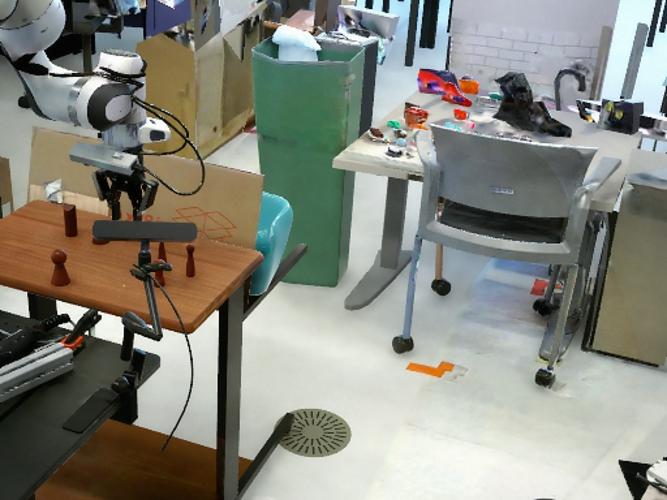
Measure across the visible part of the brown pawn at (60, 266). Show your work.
Real size ≈ 7.7 cm
Opposite edges: (60, 249), (60, 286)
Size in pixels = 286 − 249 = 37 px
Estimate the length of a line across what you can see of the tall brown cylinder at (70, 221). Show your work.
Real size ≈ 7.4 cm
Opposite edges: (69, 204), (71, 236)
Size in pixels = √((71 − 69)² + (236 − 204)²) = 32 px
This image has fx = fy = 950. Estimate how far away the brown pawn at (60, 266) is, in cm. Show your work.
Distance = focal length × real size / size in pixels = 950 × 7.7 / 37 = 197.7 cm
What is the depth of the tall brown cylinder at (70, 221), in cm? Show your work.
Distance = focal length × real size / size in pixels = 950 × 7.4 / 32 = 219.7 cm
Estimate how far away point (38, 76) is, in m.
1.710
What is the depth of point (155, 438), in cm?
259.5
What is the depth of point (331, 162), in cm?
322.5
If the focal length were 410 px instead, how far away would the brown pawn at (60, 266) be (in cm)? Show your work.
Distance = focal length × real size / size in pixels = 410 × 7.7 / 37 = 85.3 cm
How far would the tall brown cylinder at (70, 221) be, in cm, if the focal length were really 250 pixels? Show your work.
Distance = focal length × real size / size in pixels = 250 × 7.4 / 32 = 57.8 cm
